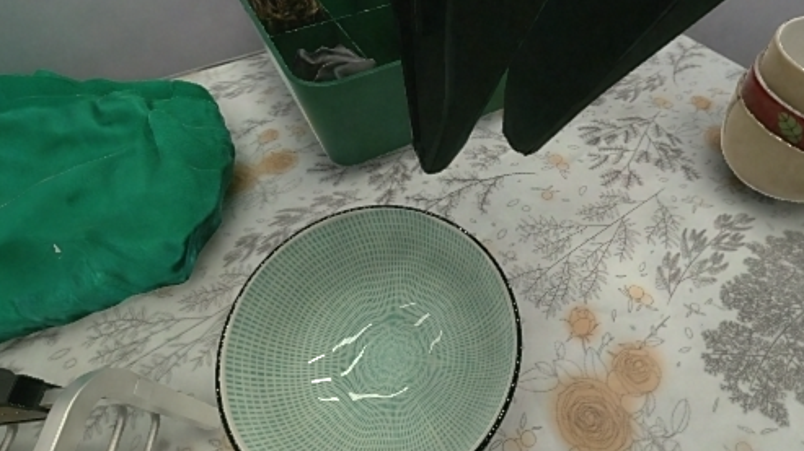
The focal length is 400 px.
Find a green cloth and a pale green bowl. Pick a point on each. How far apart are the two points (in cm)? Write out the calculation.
Green cloth: pixel (95, 181), depth ≈ 25.8 cm
Pale green bowl: pixel (364, 363), depth ≈ 18.9 cm
Offset across the image ≈ 21.1 cm
Depth offset = 25.8 − 18.9 = 6.9 cm
Total distance = √(offset across the image² + depth offset²) = √(21.1² + 6.9²) = 22.2 cm
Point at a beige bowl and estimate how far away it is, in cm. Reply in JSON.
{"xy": [790, 168], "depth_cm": 26.5}
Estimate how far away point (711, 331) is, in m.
0.25
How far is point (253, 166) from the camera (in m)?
0.34
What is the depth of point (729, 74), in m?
0.41
